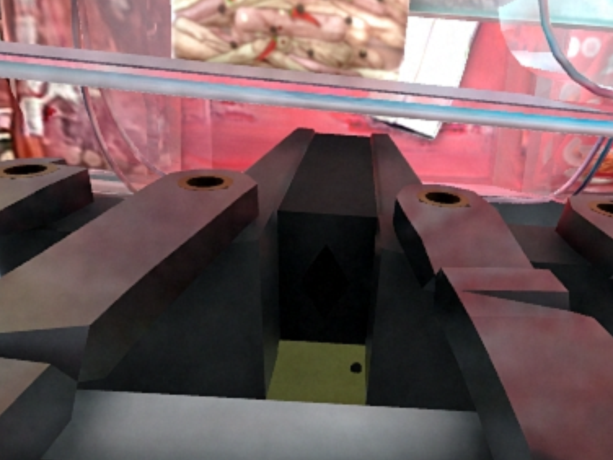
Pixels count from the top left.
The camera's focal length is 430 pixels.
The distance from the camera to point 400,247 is 4.7 cm.
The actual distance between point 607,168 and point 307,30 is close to 26.0 cm.
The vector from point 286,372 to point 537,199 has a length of 31.1 cm.
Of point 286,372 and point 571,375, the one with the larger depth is point 286,372.
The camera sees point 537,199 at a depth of 25.0 cm.
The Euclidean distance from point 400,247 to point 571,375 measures 2.6 cm.
